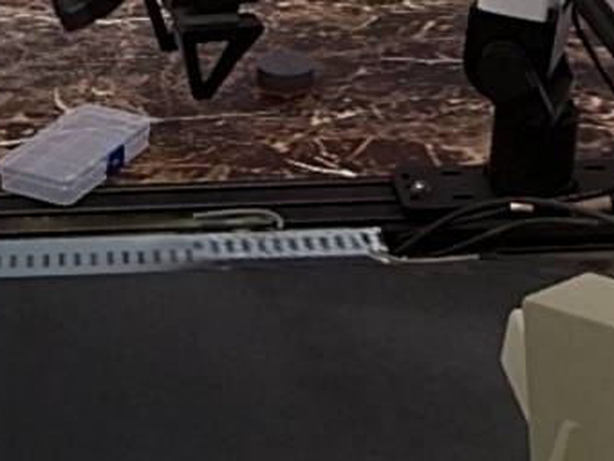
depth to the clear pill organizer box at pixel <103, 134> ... 1.31 m
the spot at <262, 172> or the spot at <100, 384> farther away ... The spot at <262, 172>
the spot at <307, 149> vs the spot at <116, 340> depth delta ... 0.27 m
